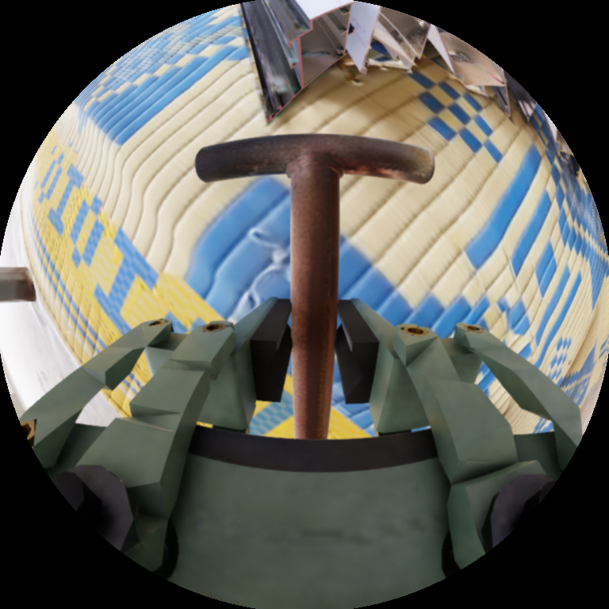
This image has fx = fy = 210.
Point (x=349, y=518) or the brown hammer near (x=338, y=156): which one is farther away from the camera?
I'd go with the brown hammer near (x=338, y=156).

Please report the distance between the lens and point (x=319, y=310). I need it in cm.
Close to 8.8 centimeters.

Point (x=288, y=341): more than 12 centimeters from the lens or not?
nope

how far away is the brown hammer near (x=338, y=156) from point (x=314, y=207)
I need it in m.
About 0.026 meters.

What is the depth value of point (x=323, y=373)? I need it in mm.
Its depth is about 96 millimeters.

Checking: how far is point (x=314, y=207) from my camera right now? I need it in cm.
7.7 centimeters or so.

